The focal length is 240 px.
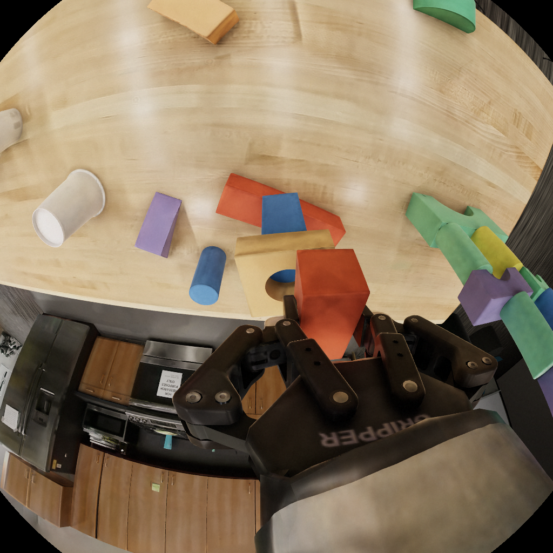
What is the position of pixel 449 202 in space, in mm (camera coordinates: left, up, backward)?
(-257, 110, -282)

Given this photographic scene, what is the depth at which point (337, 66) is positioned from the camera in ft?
0.575

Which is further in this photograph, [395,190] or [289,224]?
[395,190]

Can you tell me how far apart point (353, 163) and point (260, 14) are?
7.95 inches

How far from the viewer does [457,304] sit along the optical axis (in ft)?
1.503

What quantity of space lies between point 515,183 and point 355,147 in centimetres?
31.4

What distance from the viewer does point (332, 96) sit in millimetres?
200

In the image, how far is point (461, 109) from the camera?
0.186 metres

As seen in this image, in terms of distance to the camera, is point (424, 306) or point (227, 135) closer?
point (227, 135)

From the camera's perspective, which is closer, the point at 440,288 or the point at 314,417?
the point at 314,417

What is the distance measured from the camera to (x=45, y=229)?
0.646 feet

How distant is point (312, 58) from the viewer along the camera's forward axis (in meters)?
0.170

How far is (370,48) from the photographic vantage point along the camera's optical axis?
0.512 ft

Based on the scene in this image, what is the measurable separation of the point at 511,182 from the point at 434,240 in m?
0.236

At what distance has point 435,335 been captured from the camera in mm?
100

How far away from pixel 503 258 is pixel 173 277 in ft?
1.527

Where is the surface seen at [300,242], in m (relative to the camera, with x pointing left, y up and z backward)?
(-0.018, 0.025, -0.176)
